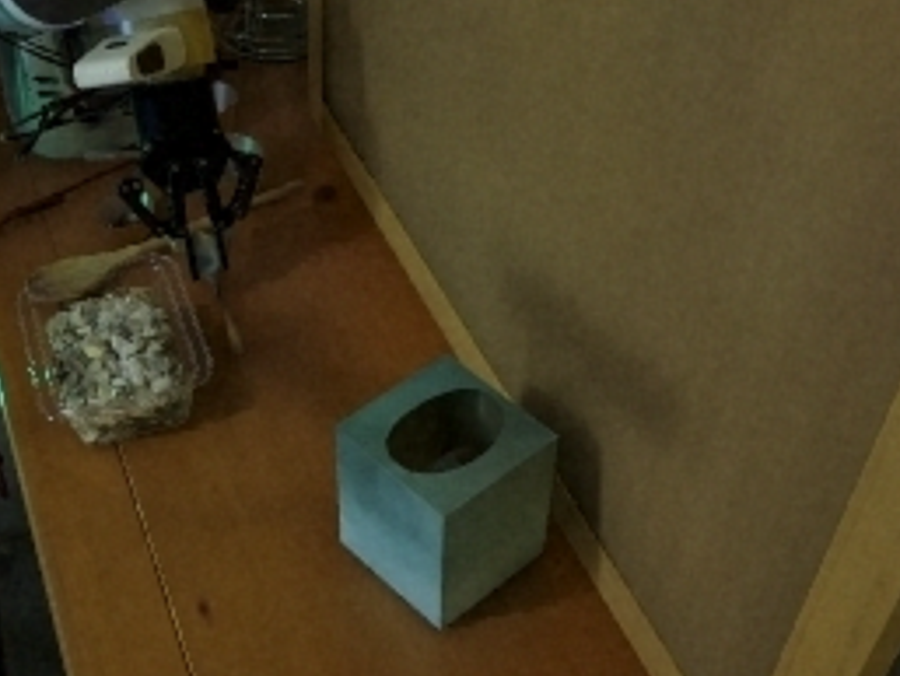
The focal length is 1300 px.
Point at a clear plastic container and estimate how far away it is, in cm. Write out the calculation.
Location: (43, 295)
Edges: (32, 372), (199, 330)
Span in the image = √((199 − 32)² + (372 − 330)²) = 172 px
Actual span ≈ 14.3 cm
Distance from the camera = focal length × actual span ÷ span in the image = 1300 × 14.3 ÷ 172 = 108.1 cm
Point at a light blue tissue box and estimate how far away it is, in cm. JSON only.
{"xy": [457, 474], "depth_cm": 88.5}
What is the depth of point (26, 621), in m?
2.064
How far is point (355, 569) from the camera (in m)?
1.001
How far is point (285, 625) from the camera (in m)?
0.970
